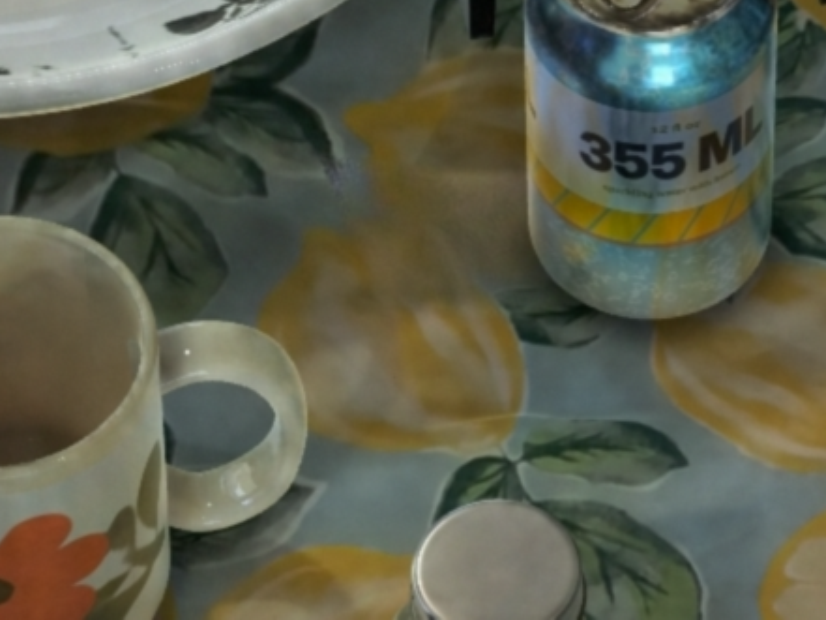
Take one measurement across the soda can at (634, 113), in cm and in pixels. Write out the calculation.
True span ≈ 6.6 cm
Opposite edges: (526, 113), (775, 113)
Apparent span = 775 - 526 = 249 px
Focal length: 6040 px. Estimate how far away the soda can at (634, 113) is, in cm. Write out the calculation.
Depth = focal length × true span / apparent span = 6040 × 6.6 / 249 = 160.1 cm
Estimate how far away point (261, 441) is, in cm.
160.7
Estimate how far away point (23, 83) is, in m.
1.596
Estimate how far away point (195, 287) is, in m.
1.638
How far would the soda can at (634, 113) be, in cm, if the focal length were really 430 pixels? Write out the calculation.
Depth = focal length × true span / apparent span = 430 × 6.6 / 249 = 11.4 cm
